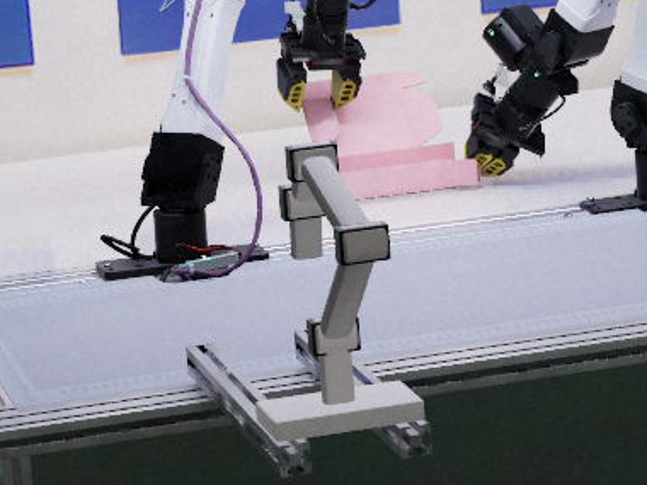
point (237, 479) distance from lens = 17.9ft
point (584, 477) distance from lens = 17.4ft
point (16, 53) distance from lens = 14.4ft
point (307, 5) distance from lens = 13.1ft
point (532, 475) distance from lens = 17.6ft
point (337, 307) distance from lens = 9.2ft
distance camera to point (494, 419) = 18.7ft
3D dist point (237, 479) to point (584, 477) = 2.0ft
